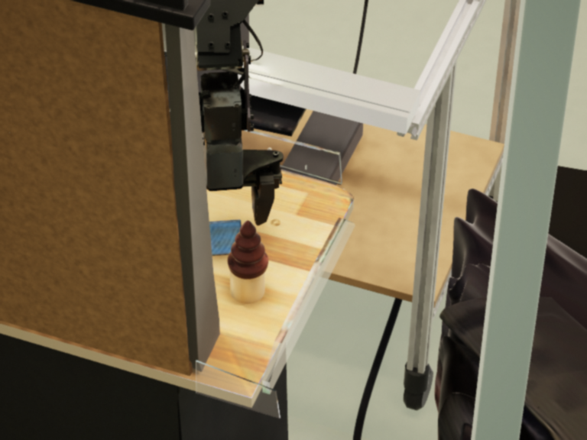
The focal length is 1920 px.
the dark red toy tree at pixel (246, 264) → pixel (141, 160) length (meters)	0.20
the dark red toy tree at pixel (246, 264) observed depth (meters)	1.54
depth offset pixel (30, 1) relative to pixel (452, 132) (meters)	-0.98
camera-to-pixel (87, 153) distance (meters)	1.39
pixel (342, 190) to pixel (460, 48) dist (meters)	0.25
